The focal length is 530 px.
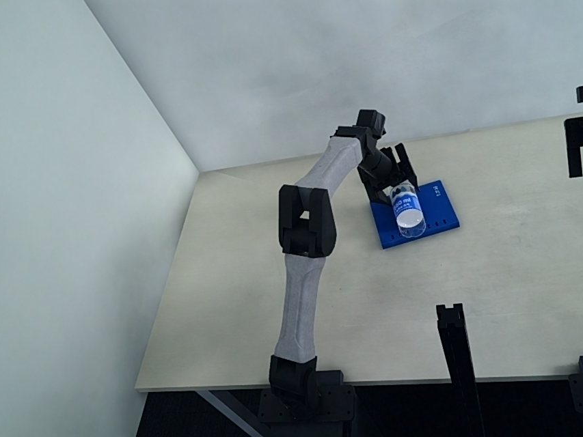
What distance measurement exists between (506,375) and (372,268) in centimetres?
38.0

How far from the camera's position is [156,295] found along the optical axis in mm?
1388

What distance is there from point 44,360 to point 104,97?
61.8cm

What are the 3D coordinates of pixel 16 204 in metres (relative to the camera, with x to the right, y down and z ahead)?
(-0.510, -0.026, 1.002)

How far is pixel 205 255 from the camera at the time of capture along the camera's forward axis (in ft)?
4.756

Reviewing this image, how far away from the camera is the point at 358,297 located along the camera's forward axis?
120.7 centimetres

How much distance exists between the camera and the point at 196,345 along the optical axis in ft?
4.176

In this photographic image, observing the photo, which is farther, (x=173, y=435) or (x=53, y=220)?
(x=173, y=435)

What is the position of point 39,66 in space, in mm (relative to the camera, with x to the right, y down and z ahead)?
(-513, -310, 1096)

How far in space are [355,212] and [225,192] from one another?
427mm

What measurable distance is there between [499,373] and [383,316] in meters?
0.266

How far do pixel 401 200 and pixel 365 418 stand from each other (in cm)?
52.6

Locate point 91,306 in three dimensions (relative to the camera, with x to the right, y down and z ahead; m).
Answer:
(-0.430, 0.190, 1.157)

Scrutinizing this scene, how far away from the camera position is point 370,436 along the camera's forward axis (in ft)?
4.164

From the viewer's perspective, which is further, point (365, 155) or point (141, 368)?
point (141, 368)

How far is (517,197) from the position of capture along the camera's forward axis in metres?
1.231

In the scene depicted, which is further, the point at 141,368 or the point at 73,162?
the point at 141,368

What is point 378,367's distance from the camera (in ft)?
3.565

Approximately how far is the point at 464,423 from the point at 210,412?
53.49 inches

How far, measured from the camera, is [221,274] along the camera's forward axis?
1.386 metres

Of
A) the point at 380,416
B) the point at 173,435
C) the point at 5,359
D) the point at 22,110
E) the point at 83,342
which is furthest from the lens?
the point at 173,435

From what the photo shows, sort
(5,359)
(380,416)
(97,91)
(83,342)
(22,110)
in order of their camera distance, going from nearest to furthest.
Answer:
1. (5,359)
2. (22,110)
3. (83,342)
4. (97,91)
5. (380,416)

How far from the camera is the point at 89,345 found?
1135 mm
